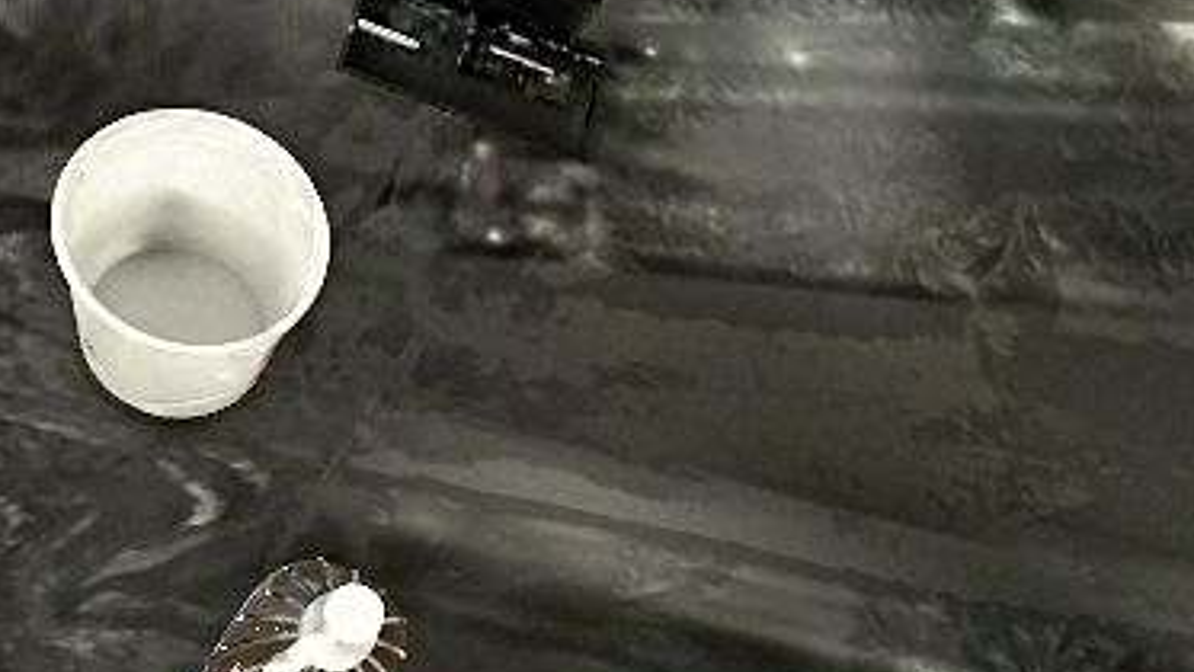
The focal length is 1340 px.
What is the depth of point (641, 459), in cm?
103.2
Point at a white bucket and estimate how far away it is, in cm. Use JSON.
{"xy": [244, 251], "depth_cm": 92.8}
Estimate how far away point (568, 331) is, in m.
1.040
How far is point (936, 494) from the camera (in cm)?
111.5
